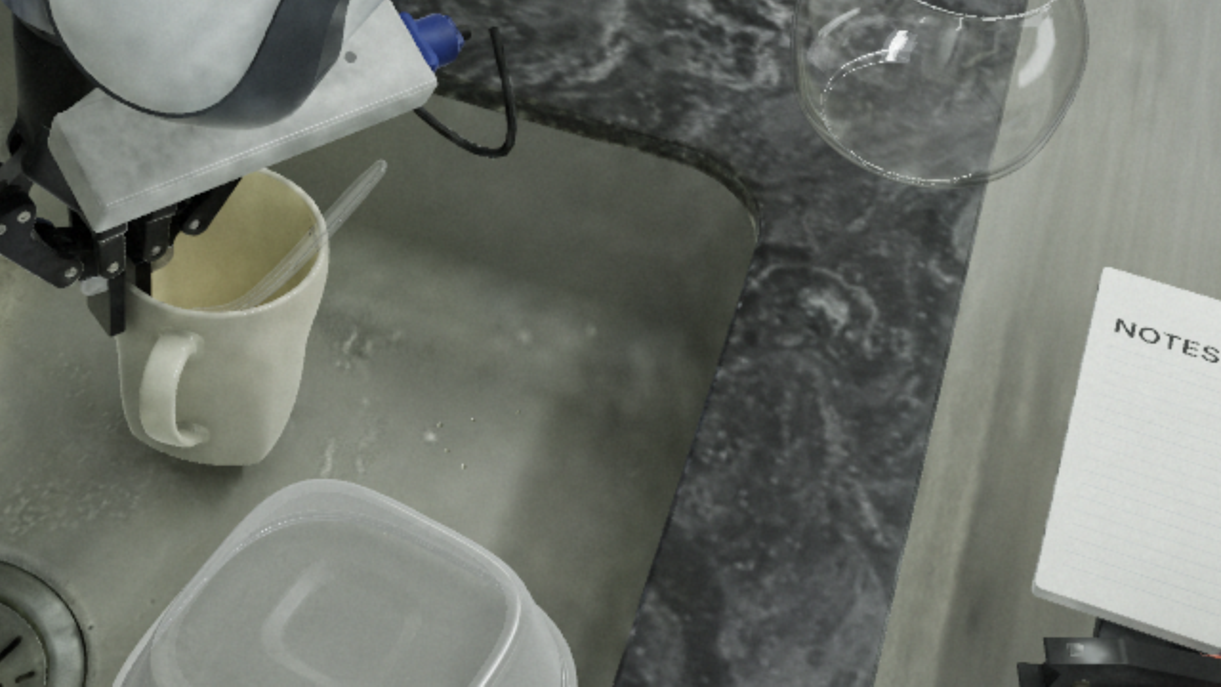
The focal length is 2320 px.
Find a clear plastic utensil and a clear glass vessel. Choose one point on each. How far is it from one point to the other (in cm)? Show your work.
Clear plastic utensil: at (351, 193), depth: about 94.9 cm
Clear glass vessel: at (914, 6), depth: about 92.9 cm
Offset in the image plane: about 23.8 cm
Depth offset = 94.9 - 92.9 = 2.0 cm
Total distance = sqrt(offset in the image plane^2 + depth offset^2) = sqrt(23.8^2 + 2.0^2) = 23.9 cm
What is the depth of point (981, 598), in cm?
190.8
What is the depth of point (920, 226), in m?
0.977
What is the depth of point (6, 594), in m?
0.990
